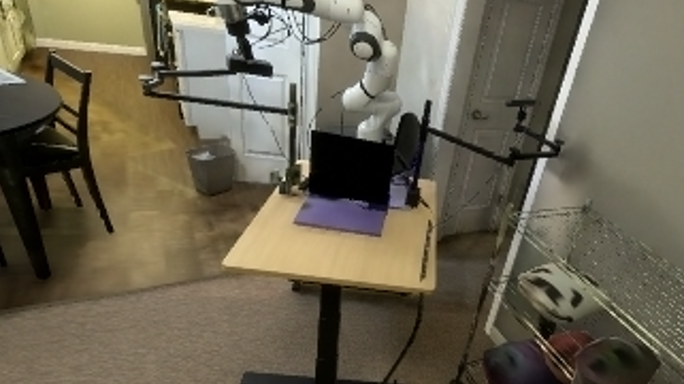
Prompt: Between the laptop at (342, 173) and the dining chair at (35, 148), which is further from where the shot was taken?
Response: The dining chair

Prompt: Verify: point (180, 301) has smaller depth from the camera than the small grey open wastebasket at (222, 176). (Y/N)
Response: Y

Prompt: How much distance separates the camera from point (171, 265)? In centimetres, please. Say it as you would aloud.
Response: Two hundred seventy-five centimetres

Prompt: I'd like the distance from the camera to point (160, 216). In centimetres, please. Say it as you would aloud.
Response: Three hundred eighteen centimetres

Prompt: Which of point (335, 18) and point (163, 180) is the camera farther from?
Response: Point (163, 180)

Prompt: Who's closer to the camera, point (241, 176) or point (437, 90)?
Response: Point (437, 90)

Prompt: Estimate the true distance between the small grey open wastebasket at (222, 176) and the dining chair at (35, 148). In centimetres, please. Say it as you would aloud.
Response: Ninety-nine centimetres

